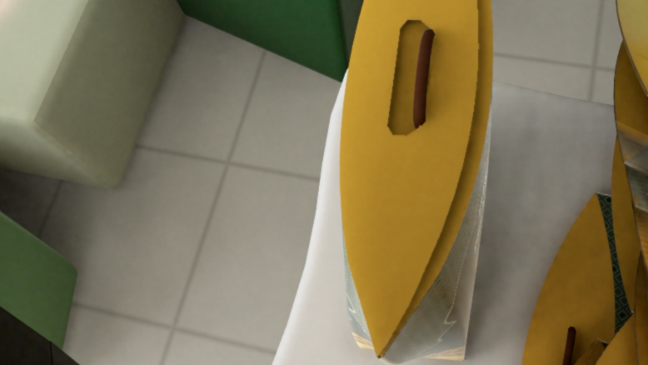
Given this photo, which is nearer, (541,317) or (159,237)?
(541,317)

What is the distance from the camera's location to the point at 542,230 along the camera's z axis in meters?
0.278

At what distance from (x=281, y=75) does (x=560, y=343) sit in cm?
101.2

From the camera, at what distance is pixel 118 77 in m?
1.101

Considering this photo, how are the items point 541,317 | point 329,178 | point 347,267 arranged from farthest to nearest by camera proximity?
point 329,178 > point 541,317 > point 347,267

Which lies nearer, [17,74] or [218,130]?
[17,74]

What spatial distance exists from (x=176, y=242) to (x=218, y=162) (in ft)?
0.533

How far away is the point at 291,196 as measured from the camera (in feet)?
3.671

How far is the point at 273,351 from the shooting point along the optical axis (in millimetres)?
1023

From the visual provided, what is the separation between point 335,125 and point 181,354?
2.716 ft

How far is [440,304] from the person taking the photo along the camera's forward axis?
0.152 metres

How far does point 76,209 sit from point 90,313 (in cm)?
19.7

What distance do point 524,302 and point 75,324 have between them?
984mm

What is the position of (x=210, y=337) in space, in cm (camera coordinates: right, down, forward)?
(-18.5, 25.3, 104.8)

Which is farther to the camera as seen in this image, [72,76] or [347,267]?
[72,76]

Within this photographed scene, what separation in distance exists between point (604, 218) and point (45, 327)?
3.171ft

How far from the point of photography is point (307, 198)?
111.3 centimetres

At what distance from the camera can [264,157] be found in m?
1.156

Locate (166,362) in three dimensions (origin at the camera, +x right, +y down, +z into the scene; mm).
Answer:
(-255, 292, 1044)

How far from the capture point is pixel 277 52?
47.27 inches

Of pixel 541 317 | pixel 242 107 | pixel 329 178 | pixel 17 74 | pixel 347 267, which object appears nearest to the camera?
pixel 347 267

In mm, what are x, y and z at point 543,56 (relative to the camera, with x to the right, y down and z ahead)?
(397, -228, 1146)

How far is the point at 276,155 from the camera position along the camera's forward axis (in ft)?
3.783
